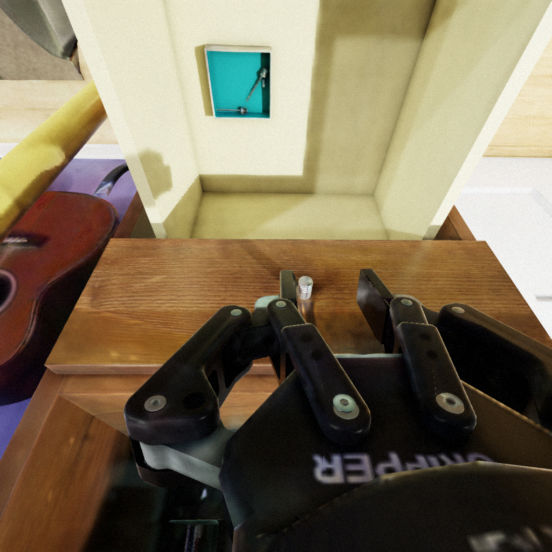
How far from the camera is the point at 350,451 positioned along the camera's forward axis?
0.066 meters

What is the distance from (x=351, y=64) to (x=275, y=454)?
0.402 metres

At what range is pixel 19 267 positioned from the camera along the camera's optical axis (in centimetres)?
56.3

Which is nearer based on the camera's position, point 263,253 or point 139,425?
point 139,425

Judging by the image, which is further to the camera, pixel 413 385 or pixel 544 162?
pixel 544 162

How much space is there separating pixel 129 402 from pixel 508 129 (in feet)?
5.110

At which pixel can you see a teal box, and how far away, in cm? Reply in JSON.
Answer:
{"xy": [243, 62], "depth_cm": 33.4}

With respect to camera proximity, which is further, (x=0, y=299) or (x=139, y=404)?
(x=0, y=299)

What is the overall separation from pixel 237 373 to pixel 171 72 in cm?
34.5

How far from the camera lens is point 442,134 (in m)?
0.283

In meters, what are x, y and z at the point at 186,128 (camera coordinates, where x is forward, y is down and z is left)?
(0.381, -0.191, 0.115)

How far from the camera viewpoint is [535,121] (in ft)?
3.701

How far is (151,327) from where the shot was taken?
0.212m

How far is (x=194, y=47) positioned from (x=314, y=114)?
0.509 feet

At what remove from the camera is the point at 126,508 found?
0.293 m

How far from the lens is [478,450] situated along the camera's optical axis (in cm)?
6.6

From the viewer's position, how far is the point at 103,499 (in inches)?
9.91

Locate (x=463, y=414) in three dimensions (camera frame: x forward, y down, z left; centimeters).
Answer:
(6.8, 3.2, -4.3)
